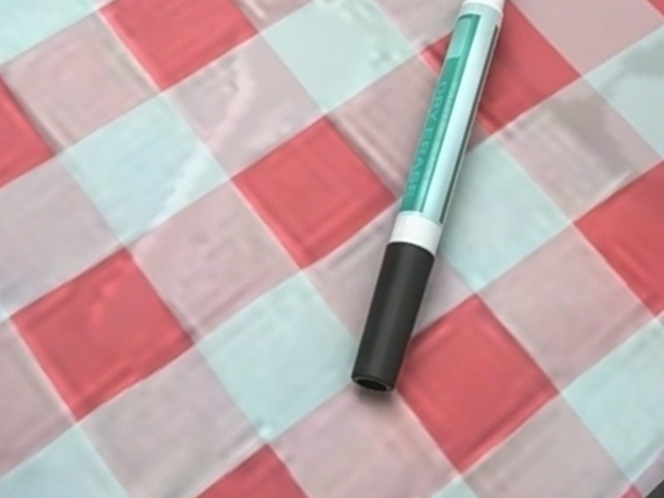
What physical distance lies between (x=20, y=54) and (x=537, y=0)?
0.595 feet

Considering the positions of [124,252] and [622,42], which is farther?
[622,42]

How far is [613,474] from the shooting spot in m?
0.38

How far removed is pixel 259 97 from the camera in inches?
17.02

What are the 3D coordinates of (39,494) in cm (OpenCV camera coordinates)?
(-8.5, 7.1, 38.3)

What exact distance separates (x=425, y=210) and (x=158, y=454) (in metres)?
0.11

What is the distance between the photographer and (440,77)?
0.42 meters

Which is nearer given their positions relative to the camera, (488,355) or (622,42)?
(488,355)

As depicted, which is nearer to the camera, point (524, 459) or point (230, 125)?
point (524, 459)

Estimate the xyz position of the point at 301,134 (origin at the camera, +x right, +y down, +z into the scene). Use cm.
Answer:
(-1.0, -3.9, 42.7)

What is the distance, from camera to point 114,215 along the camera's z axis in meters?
0.42

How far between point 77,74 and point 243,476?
150mm

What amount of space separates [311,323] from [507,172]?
0.273 feet

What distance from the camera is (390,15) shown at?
0.44 m

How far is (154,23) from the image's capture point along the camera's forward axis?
444 millimetres

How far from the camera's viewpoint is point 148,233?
414mm

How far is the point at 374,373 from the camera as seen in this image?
0.38 m
